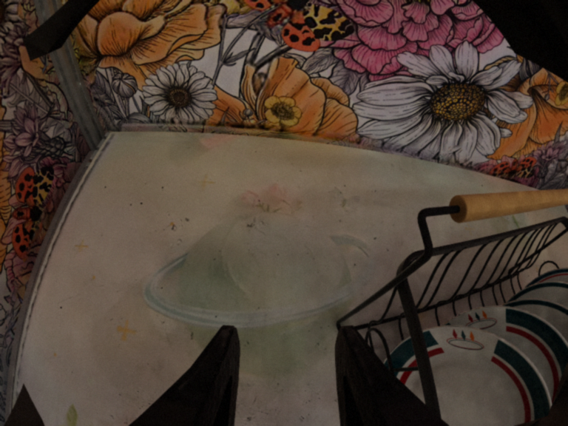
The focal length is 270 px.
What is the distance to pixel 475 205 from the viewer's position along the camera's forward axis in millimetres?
124

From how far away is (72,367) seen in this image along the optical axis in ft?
0.64

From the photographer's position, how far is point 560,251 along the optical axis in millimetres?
350

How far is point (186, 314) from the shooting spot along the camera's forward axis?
0.25 metres

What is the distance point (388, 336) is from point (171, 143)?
1.344 feet

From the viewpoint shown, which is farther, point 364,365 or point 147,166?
point 147,166

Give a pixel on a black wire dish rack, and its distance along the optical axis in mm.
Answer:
[494,206], 128 mm

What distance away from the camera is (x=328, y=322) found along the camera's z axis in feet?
0.87

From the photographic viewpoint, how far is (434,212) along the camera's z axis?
0.411 feet

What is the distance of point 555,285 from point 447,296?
14.7cm

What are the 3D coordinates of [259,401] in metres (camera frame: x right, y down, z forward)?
(-0.024, 0.185, 0.213)

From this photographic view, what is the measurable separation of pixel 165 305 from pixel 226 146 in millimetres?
248

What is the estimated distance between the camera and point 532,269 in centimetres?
32.1

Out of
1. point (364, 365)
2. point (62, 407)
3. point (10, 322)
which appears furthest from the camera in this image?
point (10, 322)

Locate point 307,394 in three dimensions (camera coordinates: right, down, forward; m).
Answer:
(0.023, 0.181, 0.221)

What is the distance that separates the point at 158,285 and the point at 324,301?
18.6 centimetres

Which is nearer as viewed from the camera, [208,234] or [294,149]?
[208,234]

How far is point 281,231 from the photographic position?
321mm
